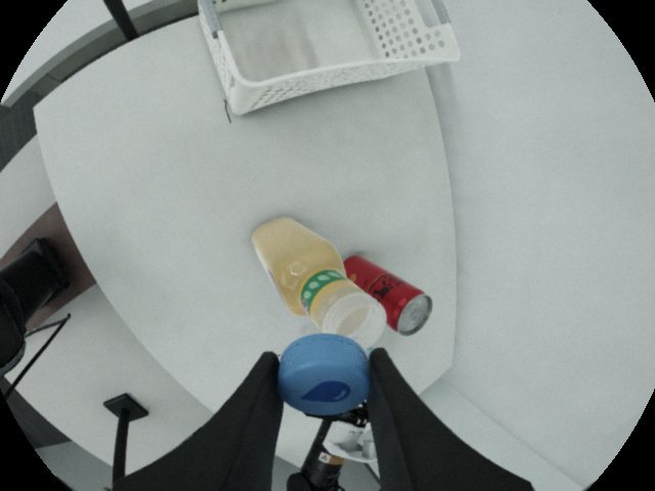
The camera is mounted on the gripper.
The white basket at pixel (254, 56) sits 23 cm from the camera.
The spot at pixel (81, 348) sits 24 cm from the camera.
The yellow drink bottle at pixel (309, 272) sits 18 cm from the camera.
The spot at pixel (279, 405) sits 7 cm from the camera.
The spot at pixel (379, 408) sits 6 cm from the camera.
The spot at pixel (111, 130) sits 18 cm from the camera.
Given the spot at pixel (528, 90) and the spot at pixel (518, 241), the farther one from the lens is the spot at pixel (518, 241).
